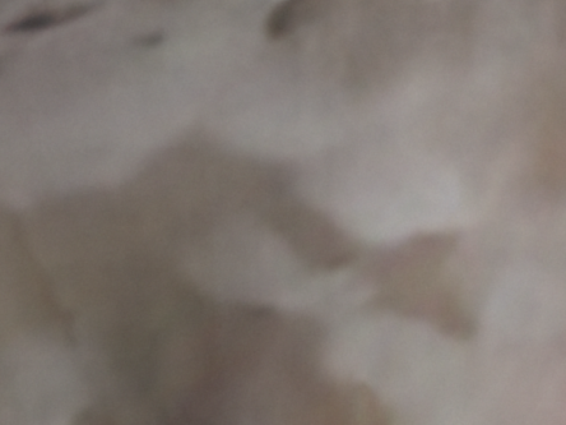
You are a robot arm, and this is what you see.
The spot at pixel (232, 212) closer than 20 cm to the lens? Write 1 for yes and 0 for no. 1
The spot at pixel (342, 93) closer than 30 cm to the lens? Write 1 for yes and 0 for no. 1
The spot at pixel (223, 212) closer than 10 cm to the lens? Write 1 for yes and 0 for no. 0
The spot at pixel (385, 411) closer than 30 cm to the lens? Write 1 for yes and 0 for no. 1
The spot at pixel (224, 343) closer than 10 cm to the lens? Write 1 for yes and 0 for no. 0
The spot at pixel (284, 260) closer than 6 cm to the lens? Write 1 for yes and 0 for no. 0
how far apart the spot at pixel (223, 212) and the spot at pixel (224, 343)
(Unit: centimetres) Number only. 2.0
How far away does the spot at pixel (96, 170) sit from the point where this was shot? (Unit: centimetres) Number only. 13.0
